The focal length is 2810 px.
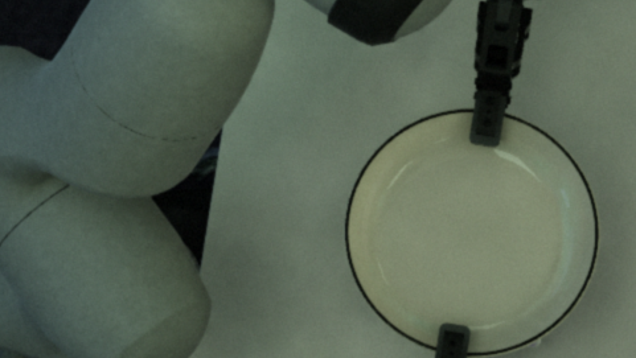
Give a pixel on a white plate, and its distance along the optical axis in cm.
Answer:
(426, 210), 204.3 cm

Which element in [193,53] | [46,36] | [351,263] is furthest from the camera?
[46,36]

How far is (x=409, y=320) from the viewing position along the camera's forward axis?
2017mm

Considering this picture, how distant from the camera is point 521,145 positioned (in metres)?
2.044

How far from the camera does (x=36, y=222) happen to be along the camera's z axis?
71.62 inches

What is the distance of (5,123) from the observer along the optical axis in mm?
1790

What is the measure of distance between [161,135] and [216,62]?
7.3 centimetres

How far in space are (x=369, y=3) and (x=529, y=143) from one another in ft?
1.431

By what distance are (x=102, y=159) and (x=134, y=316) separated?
13.4 centimetres

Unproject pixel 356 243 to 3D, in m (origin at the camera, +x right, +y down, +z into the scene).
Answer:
(0.028, 0.047, 2.025)

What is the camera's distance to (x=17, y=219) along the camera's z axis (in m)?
1.824

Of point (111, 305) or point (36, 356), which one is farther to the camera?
point (36, 356)

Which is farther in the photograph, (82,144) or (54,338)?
(54,338)

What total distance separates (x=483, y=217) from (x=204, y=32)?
0.469m

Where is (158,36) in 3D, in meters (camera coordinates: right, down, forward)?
(-0.093, -0.083, 1.629)

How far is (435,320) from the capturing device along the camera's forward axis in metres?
2.022

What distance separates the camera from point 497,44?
200.2 cm

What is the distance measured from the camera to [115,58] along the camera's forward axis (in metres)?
1.656
